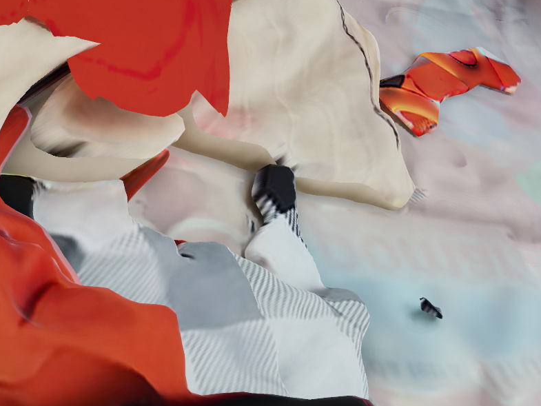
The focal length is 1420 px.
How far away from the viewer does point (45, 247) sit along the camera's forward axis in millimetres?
329

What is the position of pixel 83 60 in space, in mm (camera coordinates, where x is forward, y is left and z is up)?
(333, 44, 34)

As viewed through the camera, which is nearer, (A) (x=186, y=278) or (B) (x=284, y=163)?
(A) (x=186, y=278)

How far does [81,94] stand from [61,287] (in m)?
0.068

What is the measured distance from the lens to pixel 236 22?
447 mm

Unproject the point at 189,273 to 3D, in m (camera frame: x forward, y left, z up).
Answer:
(0.371, 0.021, -0.018)

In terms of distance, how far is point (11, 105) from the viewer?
32.2cm

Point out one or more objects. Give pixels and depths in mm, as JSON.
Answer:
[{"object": "folded orange scrap", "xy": [424, 100], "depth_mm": 502}]

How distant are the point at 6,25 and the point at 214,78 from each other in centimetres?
8.7

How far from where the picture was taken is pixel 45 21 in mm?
324

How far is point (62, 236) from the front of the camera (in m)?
0.350

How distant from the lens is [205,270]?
37.3cm

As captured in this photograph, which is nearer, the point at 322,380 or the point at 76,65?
the point at 76,65

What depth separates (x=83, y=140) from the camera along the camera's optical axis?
0.351 meters

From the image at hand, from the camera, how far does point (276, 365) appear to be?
370 millimetres

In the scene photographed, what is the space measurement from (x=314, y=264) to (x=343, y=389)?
4.9cm

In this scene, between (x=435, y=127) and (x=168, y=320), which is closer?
(x=168, y=320)

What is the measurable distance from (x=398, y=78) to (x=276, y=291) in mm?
140
